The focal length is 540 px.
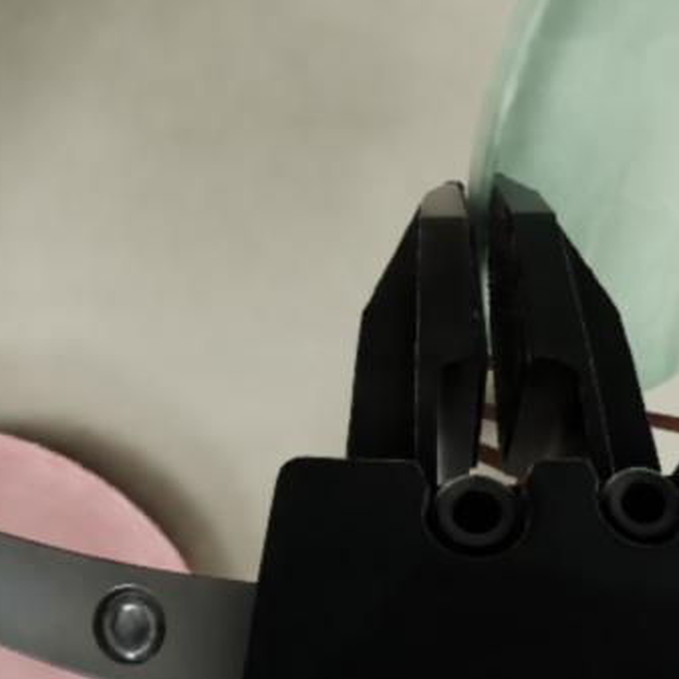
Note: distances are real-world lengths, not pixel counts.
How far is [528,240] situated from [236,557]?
23.5 centimetres

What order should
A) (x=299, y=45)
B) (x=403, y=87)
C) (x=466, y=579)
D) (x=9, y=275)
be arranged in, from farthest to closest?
1. (x=403, y=87)
2. (x=299, y=45)
3. (x=9, y=275)
4. (x=466, y=579)

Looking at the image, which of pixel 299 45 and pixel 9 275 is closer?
pixel 9 275

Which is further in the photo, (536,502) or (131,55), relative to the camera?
(131,55)

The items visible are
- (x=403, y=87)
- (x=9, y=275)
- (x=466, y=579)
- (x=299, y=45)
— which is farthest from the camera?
(x=403, y=87)

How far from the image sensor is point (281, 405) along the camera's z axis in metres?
0.254

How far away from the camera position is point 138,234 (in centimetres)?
22.5

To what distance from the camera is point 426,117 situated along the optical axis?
0.266 m

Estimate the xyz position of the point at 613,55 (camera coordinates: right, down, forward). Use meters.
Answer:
(0.061, -0.064, 0.099)

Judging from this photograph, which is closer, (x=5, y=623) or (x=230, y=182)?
(x=5, y=623)

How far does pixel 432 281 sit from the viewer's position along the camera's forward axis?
63 millimetres

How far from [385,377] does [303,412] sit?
0.652 ft

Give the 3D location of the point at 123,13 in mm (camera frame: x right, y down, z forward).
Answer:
(-109, -147, 210)

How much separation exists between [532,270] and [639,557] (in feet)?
0.137

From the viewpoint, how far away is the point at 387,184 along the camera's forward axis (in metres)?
0.262

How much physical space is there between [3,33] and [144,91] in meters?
0.080

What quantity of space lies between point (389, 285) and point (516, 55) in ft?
0.126

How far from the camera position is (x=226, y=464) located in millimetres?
247

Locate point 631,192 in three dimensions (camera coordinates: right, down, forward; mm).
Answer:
(82, -41, 132)

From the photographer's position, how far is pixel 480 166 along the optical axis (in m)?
0.082

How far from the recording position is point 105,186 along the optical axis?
218 millimetres

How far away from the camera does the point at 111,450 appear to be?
22.9 centimetres

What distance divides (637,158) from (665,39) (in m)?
0.035
